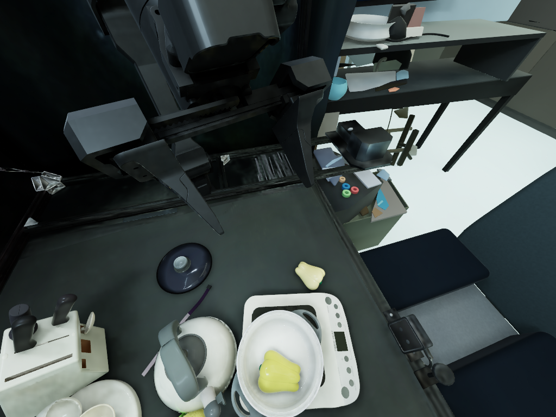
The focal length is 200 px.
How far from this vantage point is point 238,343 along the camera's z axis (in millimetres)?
356

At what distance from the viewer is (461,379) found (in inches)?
16.92

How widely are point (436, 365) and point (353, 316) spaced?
131 millimetres

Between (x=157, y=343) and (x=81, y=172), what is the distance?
57.1 centimetres

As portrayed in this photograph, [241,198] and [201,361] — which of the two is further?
[241,198]

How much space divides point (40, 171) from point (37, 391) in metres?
0.573

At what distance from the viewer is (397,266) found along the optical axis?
584 millimetres

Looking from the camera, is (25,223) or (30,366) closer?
(30,366)

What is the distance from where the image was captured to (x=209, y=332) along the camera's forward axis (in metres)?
0.315

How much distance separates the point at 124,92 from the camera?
0.501 metres

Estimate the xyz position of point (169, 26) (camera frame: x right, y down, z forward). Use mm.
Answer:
(-54, -92, 101)

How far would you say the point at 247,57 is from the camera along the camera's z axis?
0.132 m

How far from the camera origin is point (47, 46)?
1.295 ft

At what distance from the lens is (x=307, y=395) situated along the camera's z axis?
263mm

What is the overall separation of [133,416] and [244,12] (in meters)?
0.475

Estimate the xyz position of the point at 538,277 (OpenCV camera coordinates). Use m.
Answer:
(0.680, 0.179, 0.525)

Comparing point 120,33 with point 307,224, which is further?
point 307,224
